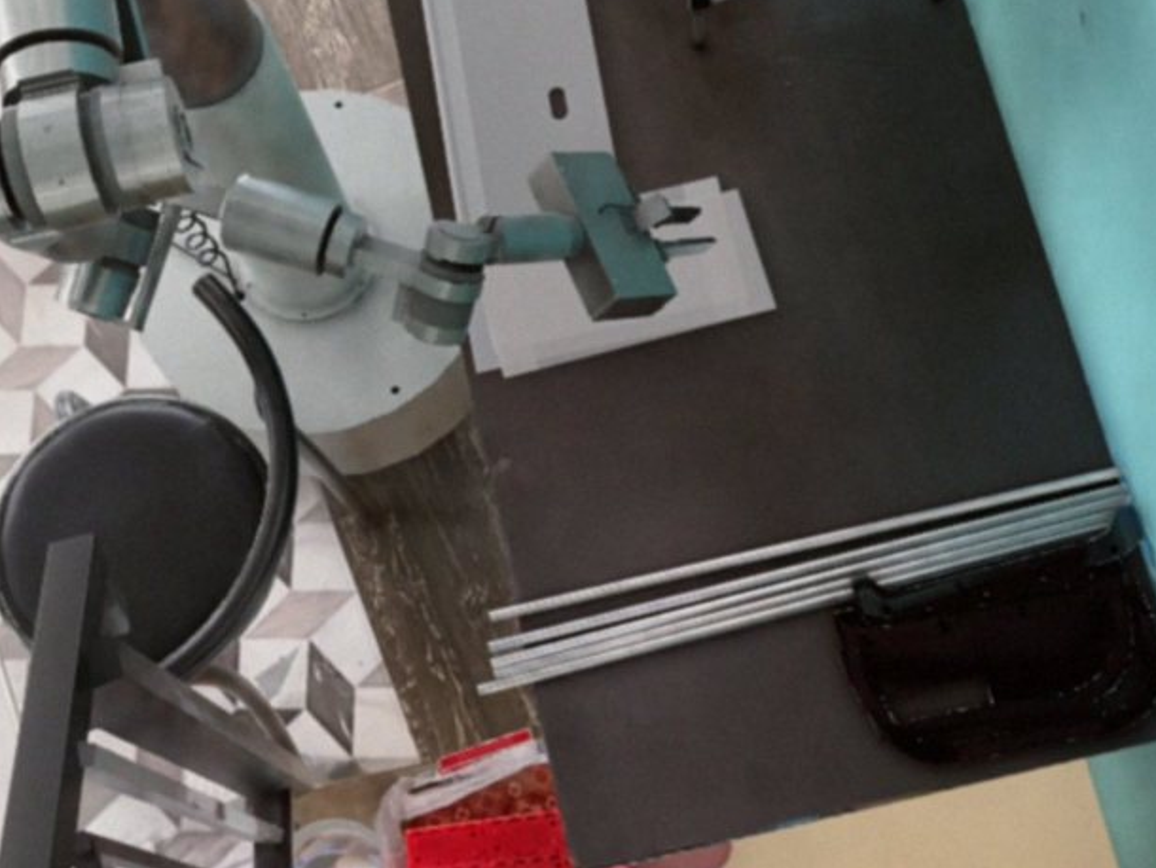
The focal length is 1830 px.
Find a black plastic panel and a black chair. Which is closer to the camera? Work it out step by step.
Black plastic panel: pixel (1039, 643), depth ≈ 177.4 cm
Black chair: pixel (165, 546), depth ≈ 220.0 cm
Comparison: 177.4 < 220.0
Closer to the camera: black plastic panel
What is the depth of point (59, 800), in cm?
128.3
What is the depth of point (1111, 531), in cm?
178.1
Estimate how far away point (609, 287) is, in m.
1.710
